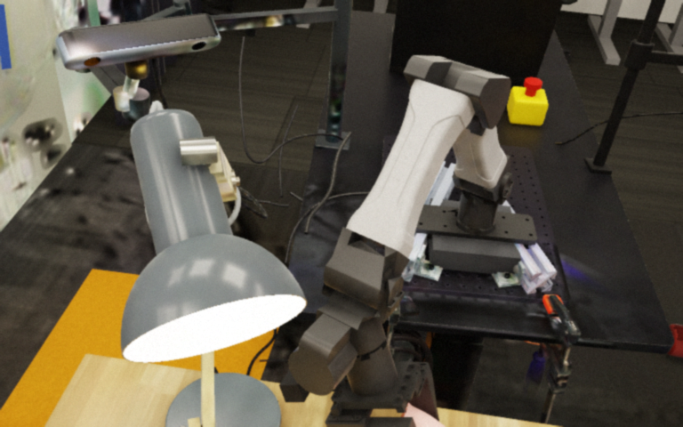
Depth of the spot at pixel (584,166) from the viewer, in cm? about 138.1 cm
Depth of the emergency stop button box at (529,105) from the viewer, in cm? about 146.5 cm
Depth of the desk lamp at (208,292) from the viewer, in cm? about 42.5 cm
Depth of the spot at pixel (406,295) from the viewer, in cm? about 105.2 cm
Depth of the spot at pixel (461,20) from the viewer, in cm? about 152.6 cm
